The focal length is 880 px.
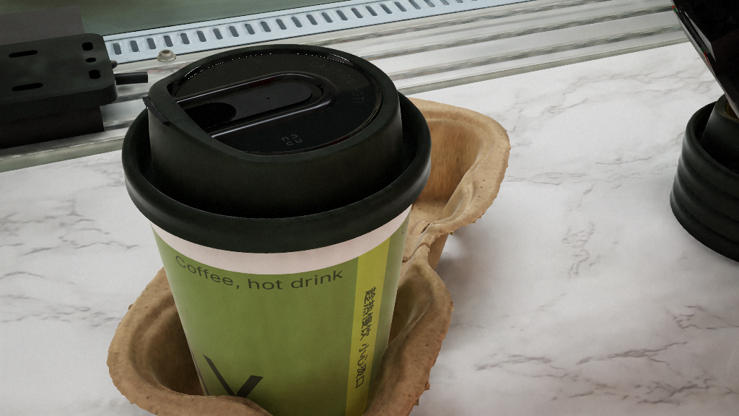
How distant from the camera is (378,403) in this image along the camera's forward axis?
10.75 inches

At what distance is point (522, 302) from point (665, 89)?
21.9cm

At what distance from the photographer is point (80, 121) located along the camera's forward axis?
481 mm

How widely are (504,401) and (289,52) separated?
0.15 meters

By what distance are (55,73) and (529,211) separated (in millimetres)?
267

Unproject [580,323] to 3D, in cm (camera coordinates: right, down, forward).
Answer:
(8.7, 4.8, 36.2)

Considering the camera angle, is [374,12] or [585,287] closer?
[585,287]

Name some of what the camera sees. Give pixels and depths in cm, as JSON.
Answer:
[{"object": "black stacked cup lid", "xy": [701, 235], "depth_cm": 40.4}]

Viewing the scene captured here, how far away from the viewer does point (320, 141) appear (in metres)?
0.23

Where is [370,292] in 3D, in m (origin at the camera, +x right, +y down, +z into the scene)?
(0.000, 0.025, 0.260)

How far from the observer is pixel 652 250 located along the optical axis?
1.316ft

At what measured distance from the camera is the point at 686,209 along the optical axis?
41.2 cm

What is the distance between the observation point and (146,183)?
237mm

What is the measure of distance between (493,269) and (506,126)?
4.91 inches

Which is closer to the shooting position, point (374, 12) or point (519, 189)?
point (519, 189)

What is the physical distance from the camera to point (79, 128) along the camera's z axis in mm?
483

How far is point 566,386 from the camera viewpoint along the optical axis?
0.34m

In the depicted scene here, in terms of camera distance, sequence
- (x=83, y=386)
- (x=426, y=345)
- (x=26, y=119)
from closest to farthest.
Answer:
(x=426, y=345) → (x=83, y=386) → (x=26, y=119)
